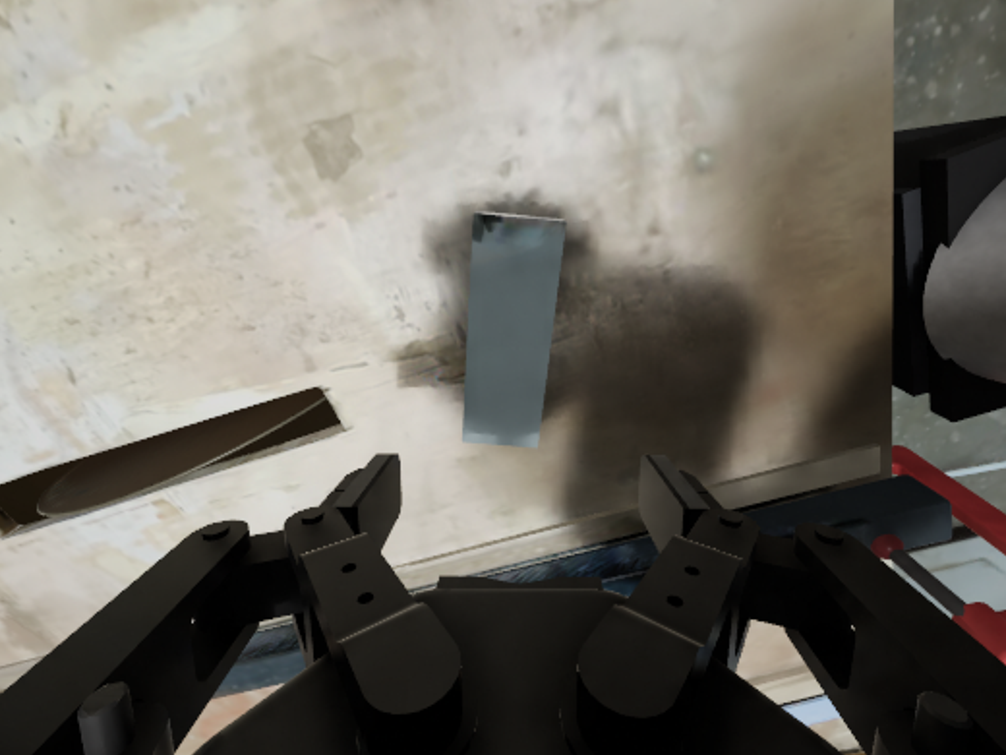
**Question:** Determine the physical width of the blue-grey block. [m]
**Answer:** 0.050 metres

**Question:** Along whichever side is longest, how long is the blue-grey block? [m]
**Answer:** 0.145 metres

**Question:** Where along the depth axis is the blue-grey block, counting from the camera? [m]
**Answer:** 0.240 metres

